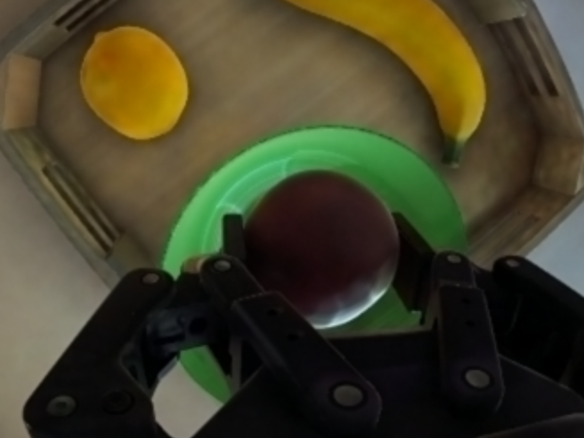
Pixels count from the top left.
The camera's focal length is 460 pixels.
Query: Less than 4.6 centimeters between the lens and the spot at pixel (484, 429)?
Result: No
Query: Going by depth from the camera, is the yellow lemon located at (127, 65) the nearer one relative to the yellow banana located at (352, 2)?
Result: Yes
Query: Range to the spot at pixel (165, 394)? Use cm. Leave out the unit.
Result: 30.9
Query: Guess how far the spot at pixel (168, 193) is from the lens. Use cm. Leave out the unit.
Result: 26.9
